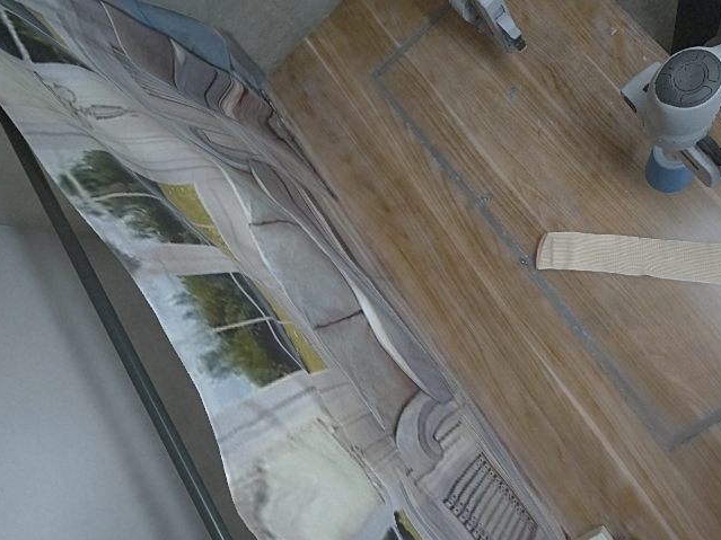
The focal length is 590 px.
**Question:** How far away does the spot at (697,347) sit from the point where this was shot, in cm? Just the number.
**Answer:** 111.8

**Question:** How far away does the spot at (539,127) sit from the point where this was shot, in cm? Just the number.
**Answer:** 126.8

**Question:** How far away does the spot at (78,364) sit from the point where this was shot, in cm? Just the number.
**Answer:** 144.0

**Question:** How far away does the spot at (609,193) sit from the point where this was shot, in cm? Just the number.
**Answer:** 120.1

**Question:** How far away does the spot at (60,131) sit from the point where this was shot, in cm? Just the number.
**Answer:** 67.3

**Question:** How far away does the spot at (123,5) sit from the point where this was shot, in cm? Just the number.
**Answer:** 112.0

